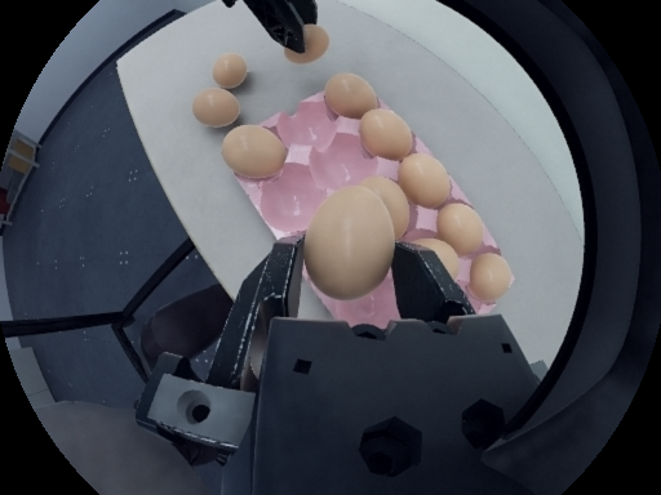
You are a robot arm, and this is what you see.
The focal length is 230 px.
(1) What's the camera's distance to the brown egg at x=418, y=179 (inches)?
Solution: ~5.7in
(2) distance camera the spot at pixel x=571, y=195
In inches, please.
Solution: ~8.5in
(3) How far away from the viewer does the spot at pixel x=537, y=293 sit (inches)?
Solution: ~7.5in
